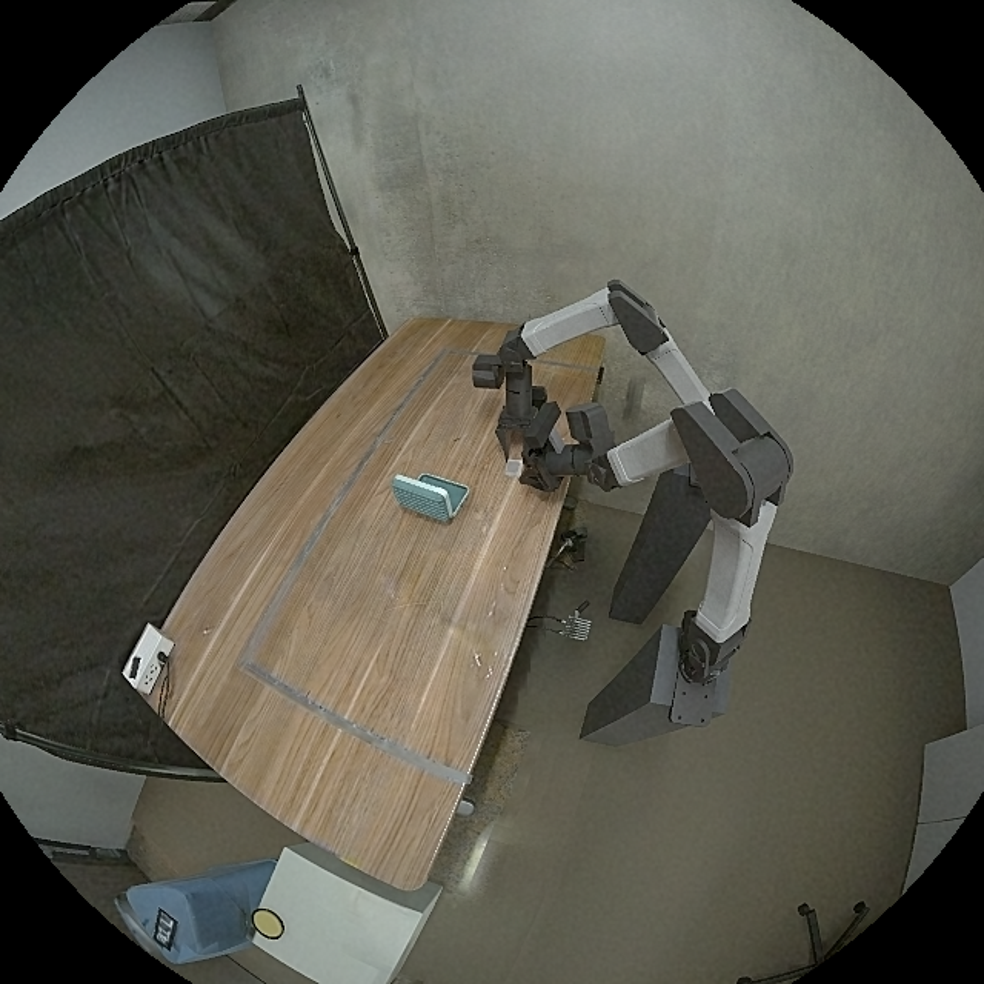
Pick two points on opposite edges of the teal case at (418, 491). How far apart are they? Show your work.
Real size ≈ 14.6 cm
Endpoints: (392, 482), (462, 506)
Size in the image = √((462 − 392)² + (506 − 482)²) = 74 px
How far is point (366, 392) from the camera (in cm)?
109.2
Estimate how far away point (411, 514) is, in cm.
80.0
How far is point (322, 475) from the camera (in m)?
0.891
